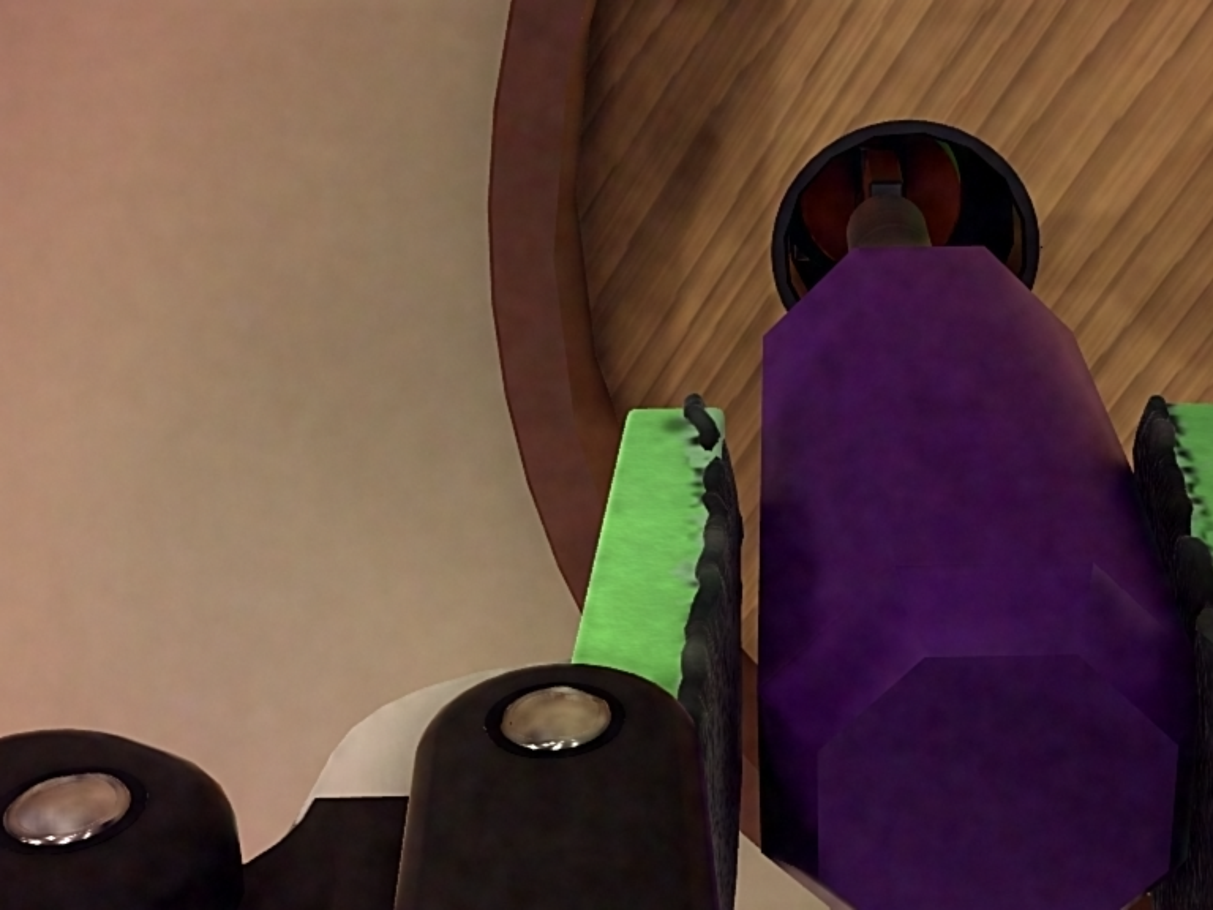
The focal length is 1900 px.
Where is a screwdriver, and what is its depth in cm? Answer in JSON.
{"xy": [973, 748], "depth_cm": 9.5}
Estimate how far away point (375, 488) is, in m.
0.249
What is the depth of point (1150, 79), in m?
0.177
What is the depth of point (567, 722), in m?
0.078
